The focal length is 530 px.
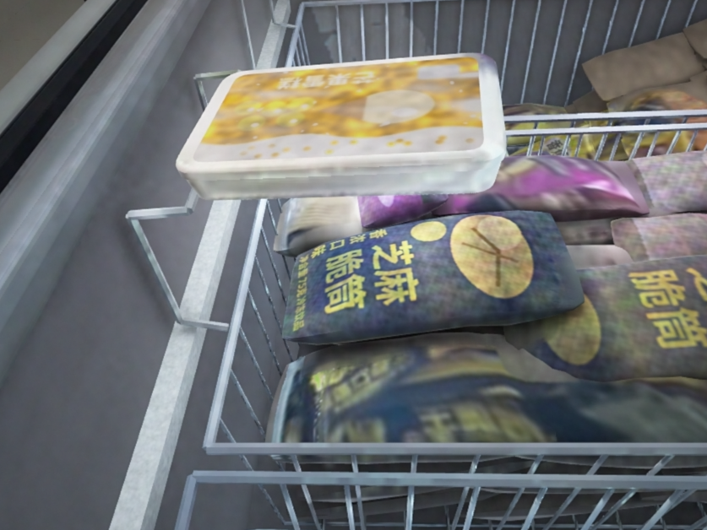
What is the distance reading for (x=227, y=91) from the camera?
0.603 ft

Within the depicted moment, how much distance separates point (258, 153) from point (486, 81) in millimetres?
75

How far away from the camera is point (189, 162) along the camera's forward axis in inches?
6.17

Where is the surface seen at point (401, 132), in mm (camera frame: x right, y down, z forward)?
(14, -38, 151)

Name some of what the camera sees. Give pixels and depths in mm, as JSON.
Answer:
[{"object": "glass-topped case", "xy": [74, 50], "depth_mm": 258}]

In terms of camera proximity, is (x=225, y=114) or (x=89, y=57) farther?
(x=89, y=57)

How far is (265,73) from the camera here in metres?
0.189

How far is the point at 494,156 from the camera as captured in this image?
0.139 meters

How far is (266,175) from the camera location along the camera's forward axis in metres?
0.151

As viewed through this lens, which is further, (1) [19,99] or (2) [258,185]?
(1) [19,99]

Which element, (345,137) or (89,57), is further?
(89,57)

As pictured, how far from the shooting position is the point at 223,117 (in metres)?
0.171

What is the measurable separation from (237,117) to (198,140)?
1.5 cm

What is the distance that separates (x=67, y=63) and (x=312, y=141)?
0.170 metres

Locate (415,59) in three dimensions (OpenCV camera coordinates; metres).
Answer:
(0.021, -0.071, 0.180)

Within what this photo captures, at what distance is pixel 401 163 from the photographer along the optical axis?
0.142 m

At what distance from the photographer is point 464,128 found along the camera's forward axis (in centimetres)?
14.8

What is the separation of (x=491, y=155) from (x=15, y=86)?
220 millimetres
